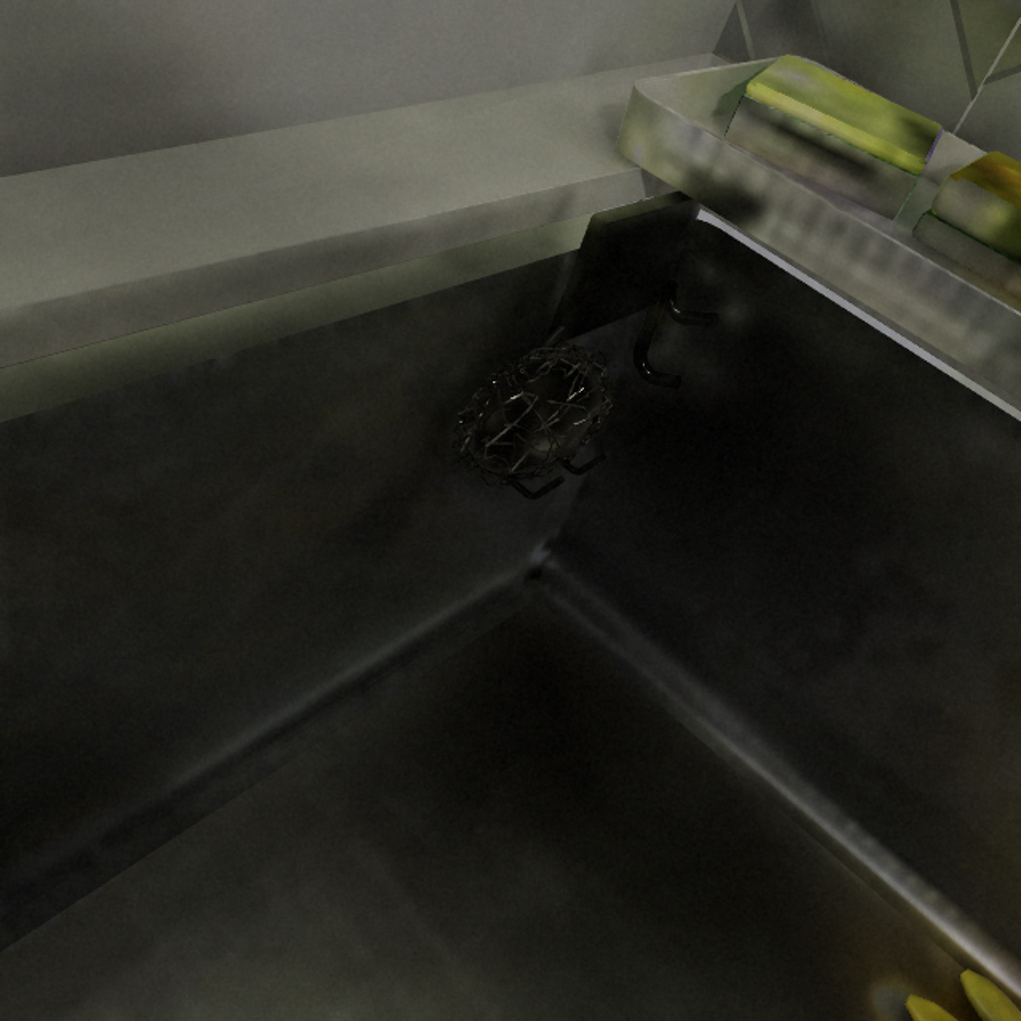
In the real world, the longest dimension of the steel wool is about 6.6 cm.
